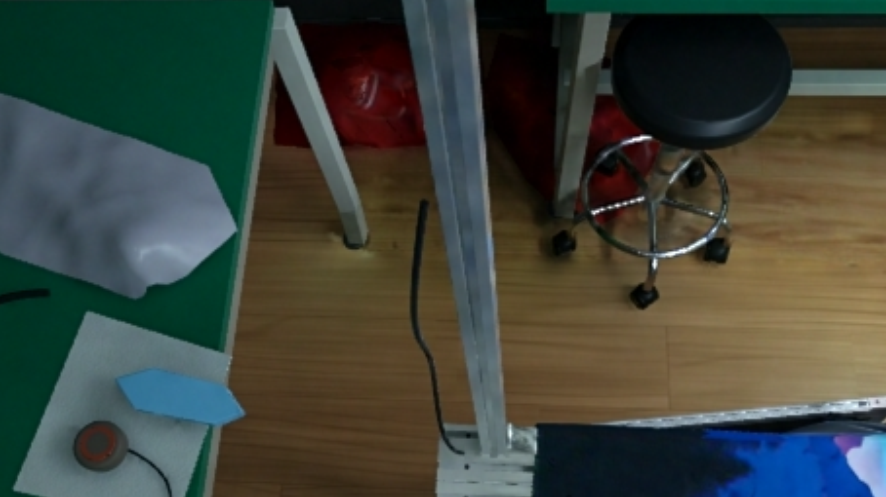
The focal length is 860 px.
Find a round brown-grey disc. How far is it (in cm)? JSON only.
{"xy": [110, 447], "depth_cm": 106.0}
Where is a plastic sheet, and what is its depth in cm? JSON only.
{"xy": [133, 195], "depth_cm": 117.8}
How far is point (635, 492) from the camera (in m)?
1.03
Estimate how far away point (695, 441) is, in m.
1.05
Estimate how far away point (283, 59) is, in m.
1.41
